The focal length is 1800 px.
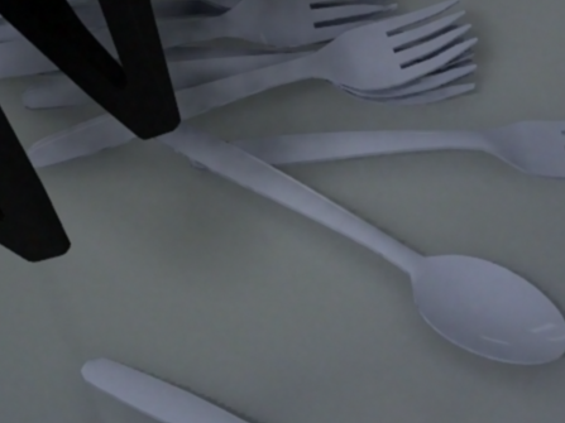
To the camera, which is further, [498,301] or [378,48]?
[378,48]

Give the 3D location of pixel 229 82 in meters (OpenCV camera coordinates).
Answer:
(-0.017, -0.040, 0.563)

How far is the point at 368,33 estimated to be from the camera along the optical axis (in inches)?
22.79

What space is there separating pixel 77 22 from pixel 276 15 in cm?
14.8

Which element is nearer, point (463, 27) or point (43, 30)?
point (43, 30)

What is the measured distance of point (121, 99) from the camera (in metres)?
0.440

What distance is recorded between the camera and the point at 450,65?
0.582 metres

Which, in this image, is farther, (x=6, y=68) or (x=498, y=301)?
(x=6, y=68)

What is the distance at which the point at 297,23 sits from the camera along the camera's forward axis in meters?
0.582

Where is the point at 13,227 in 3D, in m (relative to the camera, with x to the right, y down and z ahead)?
(-0.061, 0.004, 0.408)

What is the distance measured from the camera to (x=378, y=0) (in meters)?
0.610

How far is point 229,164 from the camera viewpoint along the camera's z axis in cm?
55.7

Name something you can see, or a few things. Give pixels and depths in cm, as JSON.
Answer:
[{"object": "white plastic fork", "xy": [531, 149], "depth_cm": 57.8}]

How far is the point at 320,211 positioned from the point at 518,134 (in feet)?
0.256

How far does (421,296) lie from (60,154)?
0.121 meters

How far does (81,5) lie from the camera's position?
0.598 meters

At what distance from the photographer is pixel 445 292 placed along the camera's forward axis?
0.536m
